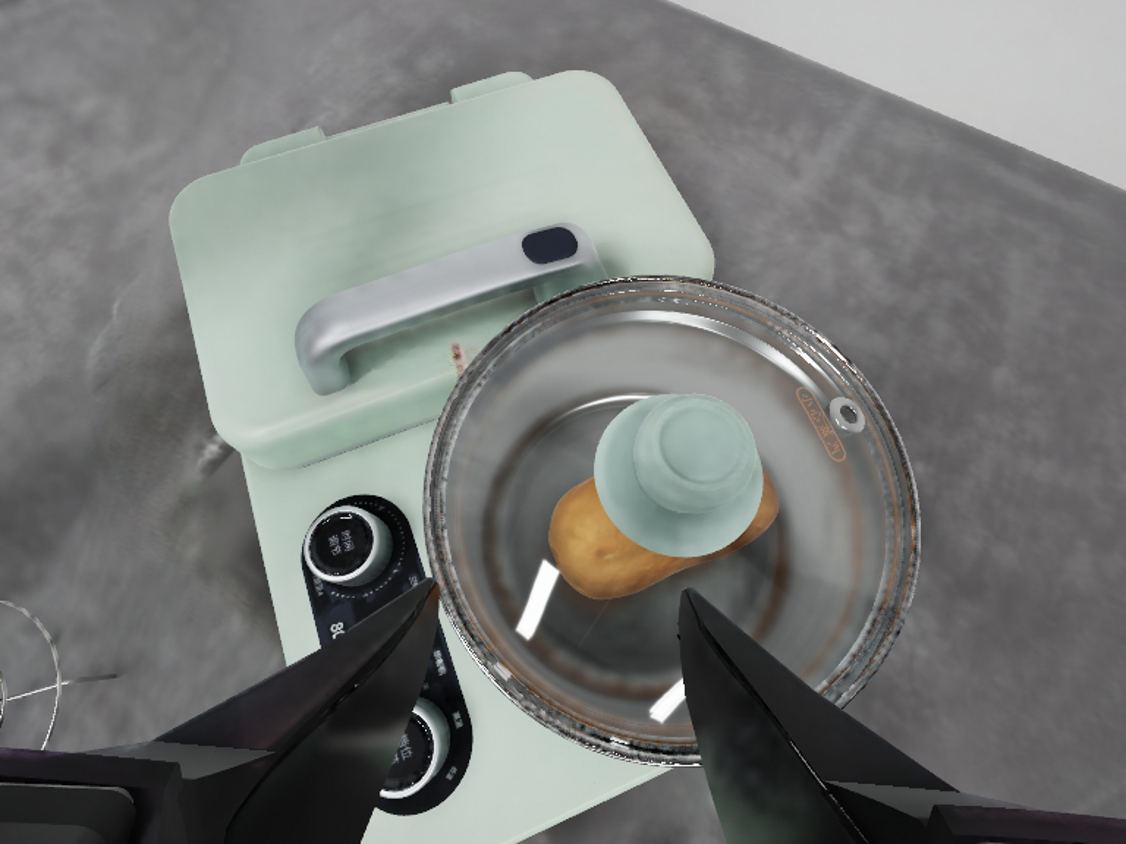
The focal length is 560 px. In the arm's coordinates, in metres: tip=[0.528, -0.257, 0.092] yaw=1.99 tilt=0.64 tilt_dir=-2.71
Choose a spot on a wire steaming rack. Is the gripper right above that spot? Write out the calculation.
Wire steaming rack: pixel (60, 683)
Going straight down, the gripper lands at: (562, 611)
Offset right in the image ~ -0.236 m
Offset up in the image ~ -0.041 m
Image right, in the arm's axes = (cos(yaw), sin(yaw)) = (cos(1.99), sin(1.99)) = (-0.407, 0.913)
Image up, in the arm's axes = (-sin(yaw), cos(yaw)) = (-0.913, -0.407)
Move = offset right * image right + offset up * image up = -0.236 * (-0.407, 0.913) + (-0.041) * (-0.913, -0.407) = (0.133, -0.199) m
Goal = tip + move = (0.528, -0.257) + (0.133, -0.199) = (0.661, -0.456) m
Length of the move = sqrt(0.133**2 + (-0.199)**2) = 0.239 m
Lined up (within 0.02 m)? 0.239 >= 0.02, so no
